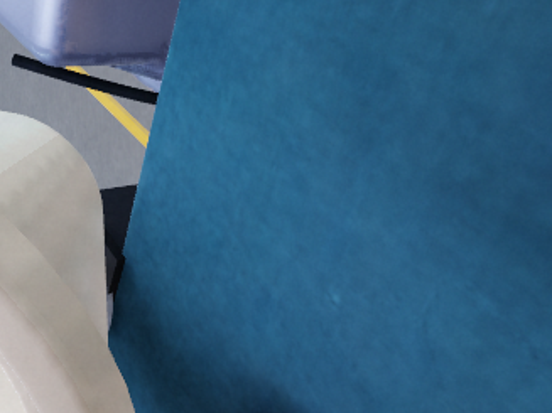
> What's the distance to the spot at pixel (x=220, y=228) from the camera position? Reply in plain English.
488mm from the camera.
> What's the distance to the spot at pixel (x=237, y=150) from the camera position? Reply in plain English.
462mm from the camera.
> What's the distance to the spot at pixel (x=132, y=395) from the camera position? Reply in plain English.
632mm from the camera.
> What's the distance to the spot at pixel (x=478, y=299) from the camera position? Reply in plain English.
348mm from the camera.
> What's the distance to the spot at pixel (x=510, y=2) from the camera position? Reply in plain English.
315mm from the camera.
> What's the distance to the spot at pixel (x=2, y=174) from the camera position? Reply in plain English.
66mm from the camera.
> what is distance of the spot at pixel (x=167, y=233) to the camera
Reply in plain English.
542mm or so.
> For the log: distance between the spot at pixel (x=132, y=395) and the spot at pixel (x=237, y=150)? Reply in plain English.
Somewhere around 315mm.
